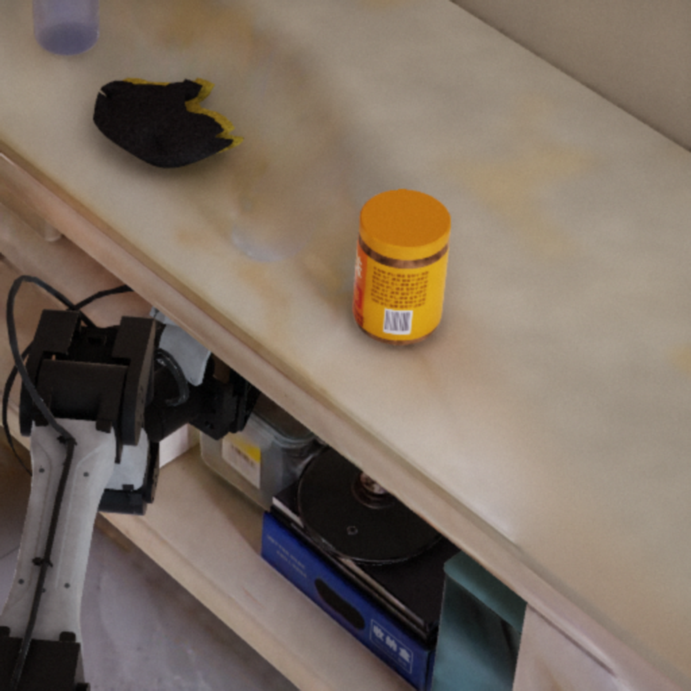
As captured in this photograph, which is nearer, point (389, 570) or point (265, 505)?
point (389, 570)

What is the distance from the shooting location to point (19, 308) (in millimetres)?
2264

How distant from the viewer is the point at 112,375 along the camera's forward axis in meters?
1.779

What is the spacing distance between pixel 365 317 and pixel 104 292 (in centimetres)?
32.5

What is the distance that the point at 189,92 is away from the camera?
212.6cm

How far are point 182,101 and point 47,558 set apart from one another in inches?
22.83

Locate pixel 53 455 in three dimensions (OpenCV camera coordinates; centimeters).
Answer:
(-22.1, 8.3, 173.8)

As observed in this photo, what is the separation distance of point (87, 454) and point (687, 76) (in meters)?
0.726

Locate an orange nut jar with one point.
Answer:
(415, 300)

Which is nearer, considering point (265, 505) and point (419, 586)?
point (419, 586)

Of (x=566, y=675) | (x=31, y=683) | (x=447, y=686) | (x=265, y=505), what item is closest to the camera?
(x=31, y=683)

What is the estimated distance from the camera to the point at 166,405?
6.900 ft

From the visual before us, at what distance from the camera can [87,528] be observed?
171.3cm

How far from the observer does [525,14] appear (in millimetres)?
2259

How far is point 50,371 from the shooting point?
177.9 cm

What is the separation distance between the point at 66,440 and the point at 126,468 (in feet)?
0.739

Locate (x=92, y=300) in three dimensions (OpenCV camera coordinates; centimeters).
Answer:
(-23.8, -4.2, 215.3)

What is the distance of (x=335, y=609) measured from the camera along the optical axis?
7.145 ft

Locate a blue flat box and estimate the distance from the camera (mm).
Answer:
(379,625), 2126 mm
